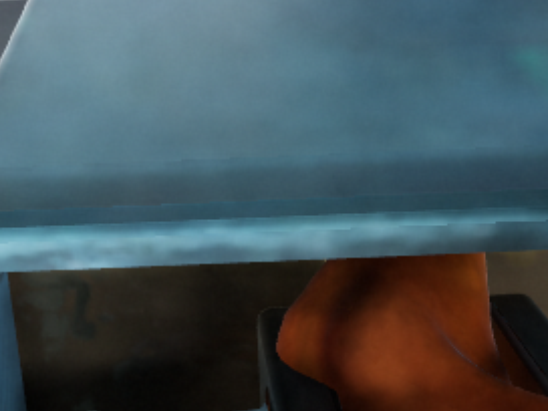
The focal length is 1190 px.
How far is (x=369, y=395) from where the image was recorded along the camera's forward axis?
0.451ft

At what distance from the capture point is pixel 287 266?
19.0 cm

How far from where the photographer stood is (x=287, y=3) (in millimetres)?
208

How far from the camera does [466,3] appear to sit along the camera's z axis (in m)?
0.207

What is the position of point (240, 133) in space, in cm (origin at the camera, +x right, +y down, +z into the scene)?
(-0.5, -1.0, 16.4)

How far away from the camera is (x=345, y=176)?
151 millimetres

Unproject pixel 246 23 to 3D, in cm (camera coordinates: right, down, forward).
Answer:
(-0.5, -3.1, 20.0)

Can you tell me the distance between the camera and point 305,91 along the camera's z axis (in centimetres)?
17.6

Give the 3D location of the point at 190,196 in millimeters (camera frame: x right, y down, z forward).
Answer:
(-10, -1, 147)

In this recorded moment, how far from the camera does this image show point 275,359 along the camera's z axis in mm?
149

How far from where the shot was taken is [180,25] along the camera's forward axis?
200mm

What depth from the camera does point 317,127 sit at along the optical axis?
0.542 ft
